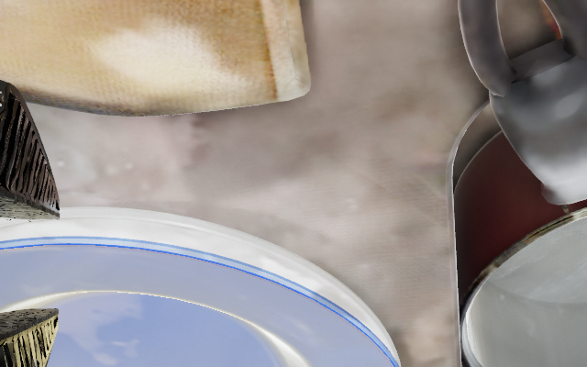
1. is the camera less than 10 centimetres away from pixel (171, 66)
No
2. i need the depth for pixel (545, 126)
20 centimetres
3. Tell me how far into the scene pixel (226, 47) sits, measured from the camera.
20 centimetres
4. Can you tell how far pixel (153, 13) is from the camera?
19 centimetres
